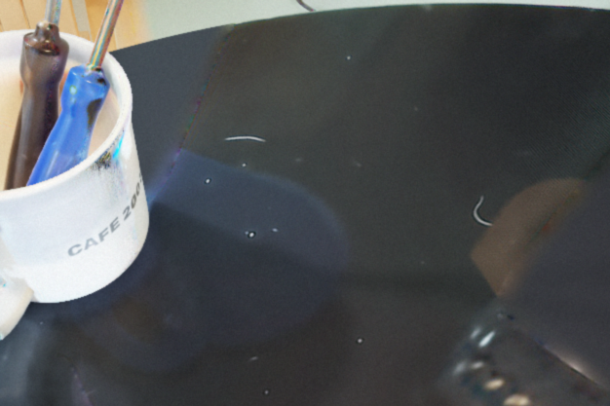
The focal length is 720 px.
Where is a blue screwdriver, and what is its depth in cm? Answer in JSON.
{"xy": [76, 136], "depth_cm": 25.2}
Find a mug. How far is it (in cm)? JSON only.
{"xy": [99, 238], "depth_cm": 25.0}
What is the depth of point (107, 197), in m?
0.24
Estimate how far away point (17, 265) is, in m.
0.25
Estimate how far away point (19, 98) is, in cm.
27.4
